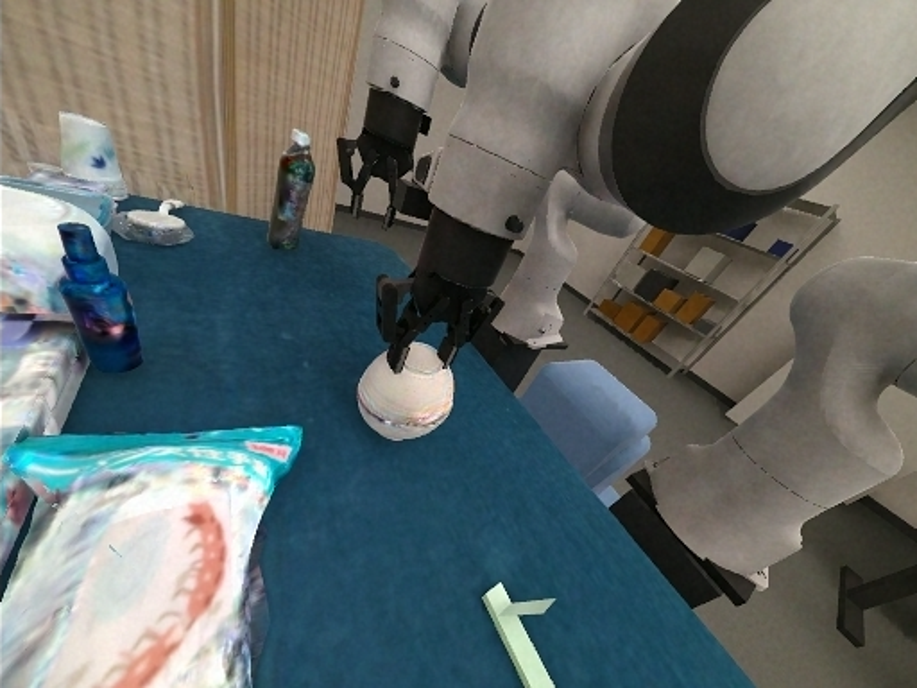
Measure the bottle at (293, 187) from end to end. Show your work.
True size ~ 21.0 cm
Edge pixels: (284, 247), (300, 143)
Apparent size = sqrt((300 - 284)**2 + (247 - 143)**2) = 105 px
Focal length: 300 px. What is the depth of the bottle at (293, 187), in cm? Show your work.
Depth = focal length * true size / apparent size = 300 * 21.0 / 105 = 60.0 cm
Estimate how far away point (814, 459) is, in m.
0.321
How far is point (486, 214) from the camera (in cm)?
21.3
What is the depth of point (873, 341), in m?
0.298
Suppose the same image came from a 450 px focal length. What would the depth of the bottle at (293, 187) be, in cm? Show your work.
Depth = focal length * true size / apparent size = 450 * 21.0 / 105 = 90.0 cm
